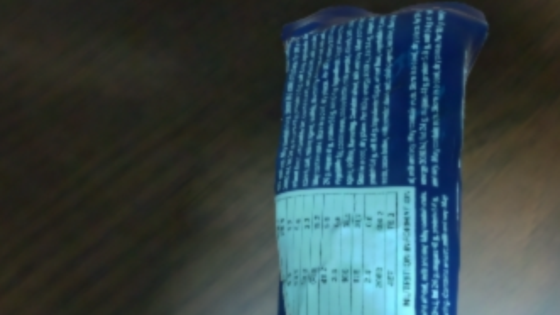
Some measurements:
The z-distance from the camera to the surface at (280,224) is 99 millimetres.
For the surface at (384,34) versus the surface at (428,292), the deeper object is the surface at (384,34).
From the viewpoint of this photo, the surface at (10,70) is 179 millimetres away.
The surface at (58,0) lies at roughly 182 millimetres from the camera.
